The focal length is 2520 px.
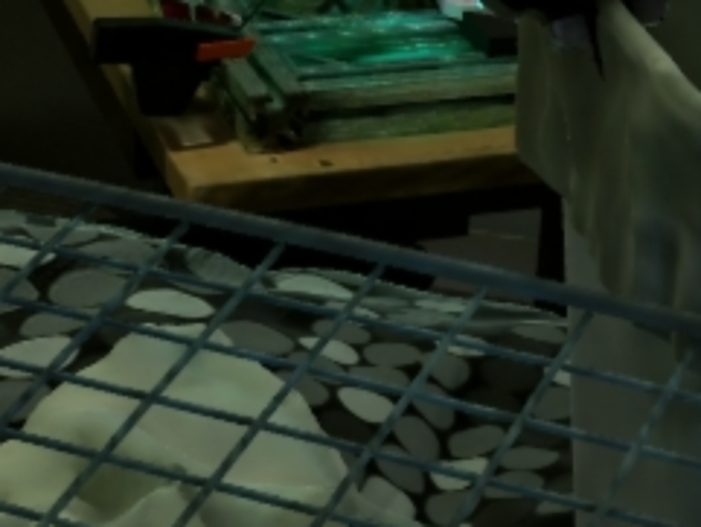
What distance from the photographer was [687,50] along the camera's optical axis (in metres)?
1.036

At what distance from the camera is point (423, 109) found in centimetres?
157.5

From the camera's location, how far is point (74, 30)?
7.432 ft

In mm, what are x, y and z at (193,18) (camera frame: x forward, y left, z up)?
(1630, 102, 158)

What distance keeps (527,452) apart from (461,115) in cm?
39.1

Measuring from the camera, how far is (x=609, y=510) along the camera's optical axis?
0.556 metres

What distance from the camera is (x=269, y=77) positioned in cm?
155.7

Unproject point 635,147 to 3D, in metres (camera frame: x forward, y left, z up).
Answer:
(0.857, -0.096, 0.039)

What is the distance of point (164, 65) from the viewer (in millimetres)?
1562

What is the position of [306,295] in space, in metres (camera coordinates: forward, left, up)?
(1.337, 0.023, -0.017)

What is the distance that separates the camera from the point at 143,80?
5.127ft

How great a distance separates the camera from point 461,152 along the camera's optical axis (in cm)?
155.1

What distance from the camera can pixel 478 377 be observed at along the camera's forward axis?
1288mm
